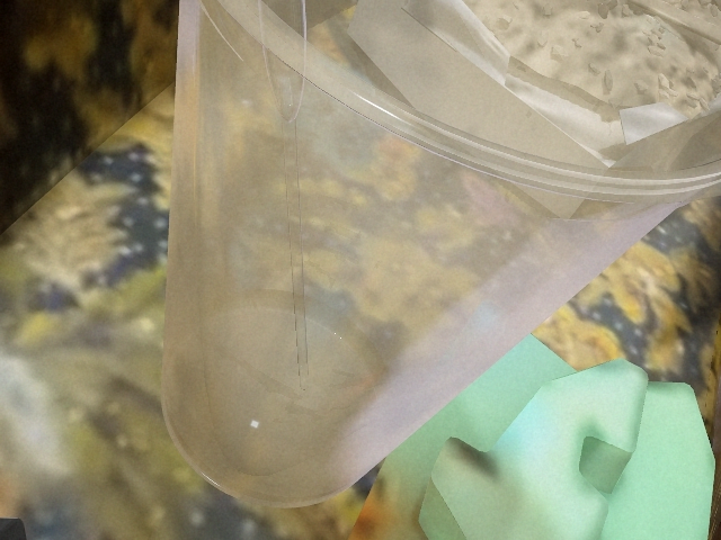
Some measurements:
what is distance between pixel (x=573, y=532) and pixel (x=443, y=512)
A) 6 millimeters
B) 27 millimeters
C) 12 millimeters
B) 27 millimeters

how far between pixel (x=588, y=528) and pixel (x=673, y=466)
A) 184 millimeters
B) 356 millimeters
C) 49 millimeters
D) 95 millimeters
C) 49 millimeters

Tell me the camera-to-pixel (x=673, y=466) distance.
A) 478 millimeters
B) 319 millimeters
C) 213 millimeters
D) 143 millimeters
C) 213 millimeters

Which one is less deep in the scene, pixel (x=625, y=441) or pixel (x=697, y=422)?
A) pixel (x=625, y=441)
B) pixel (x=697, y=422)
A) pixel (x=625, y=441)

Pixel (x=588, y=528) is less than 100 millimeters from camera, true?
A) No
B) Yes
A) No

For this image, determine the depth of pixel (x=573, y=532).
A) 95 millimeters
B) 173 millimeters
B) 173 millimeters

